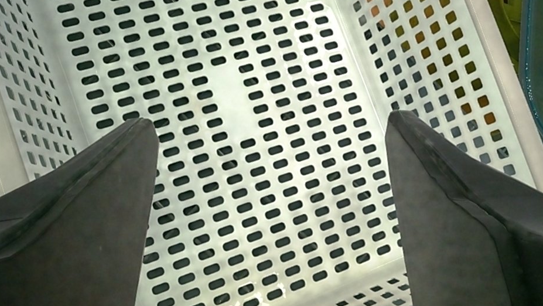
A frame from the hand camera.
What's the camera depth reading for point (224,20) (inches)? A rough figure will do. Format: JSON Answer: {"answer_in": 16}
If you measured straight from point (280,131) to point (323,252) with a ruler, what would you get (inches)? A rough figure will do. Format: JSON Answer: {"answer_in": 3}
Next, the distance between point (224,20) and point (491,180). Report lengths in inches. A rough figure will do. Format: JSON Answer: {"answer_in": 13}
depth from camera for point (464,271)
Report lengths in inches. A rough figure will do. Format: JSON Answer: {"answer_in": 4}
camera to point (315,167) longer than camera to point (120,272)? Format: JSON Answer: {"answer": true}
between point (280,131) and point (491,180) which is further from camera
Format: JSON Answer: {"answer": "point (280,131)"}
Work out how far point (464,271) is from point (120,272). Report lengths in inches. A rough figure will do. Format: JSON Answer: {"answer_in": 3}
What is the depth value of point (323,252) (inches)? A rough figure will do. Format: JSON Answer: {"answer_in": 15}
